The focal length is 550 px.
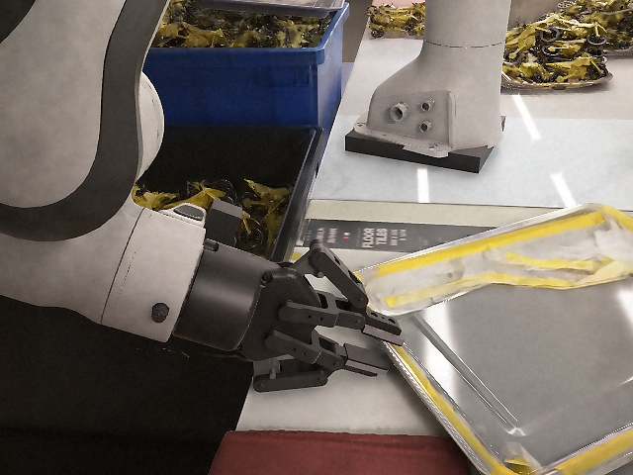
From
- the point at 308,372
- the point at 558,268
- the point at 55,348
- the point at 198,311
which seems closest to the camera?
the point at 198,311

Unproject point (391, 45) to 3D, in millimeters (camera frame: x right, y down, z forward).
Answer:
(198, -509, 1443)

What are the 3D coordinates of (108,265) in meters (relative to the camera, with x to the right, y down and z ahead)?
(-0.134, 0.018, 0.350)

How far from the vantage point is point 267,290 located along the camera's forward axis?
1.314 feet

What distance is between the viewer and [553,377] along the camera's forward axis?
44.0 cm

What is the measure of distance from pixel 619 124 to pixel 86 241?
0.87 m

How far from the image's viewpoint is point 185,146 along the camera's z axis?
928 mm

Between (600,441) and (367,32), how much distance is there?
1.42m

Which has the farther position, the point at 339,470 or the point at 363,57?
the point at 363,57

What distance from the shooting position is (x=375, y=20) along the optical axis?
151.9cm

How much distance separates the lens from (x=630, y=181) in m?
0.72

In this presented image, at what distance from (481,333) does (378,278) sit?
0.11 m

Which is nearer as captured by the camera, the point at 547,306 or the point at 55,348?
the point at 547,306

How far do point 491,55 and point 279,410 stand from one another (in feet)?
1.78

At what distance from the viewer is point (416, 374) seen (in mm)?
424

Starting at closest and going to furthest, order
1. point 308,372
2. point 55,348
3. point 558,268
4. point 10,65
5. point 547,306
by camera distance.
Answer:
point 10,65
point 308,372
point 547,306
point 558,268
point 55,348

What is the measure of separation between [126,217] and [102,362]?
1.233 feet

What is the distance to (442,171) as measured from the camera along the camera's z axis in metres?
0.77

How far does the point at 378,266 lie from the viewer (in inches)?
21.45

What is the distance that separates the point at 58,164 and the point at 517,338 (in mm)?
393

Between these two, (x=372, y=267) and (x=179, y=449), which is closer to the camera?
(x=372, y=267)

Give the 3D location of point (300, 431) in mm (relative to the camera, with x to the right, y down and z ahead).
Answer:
(-12, 144, 405)

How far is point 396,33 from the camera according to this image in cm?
152.4
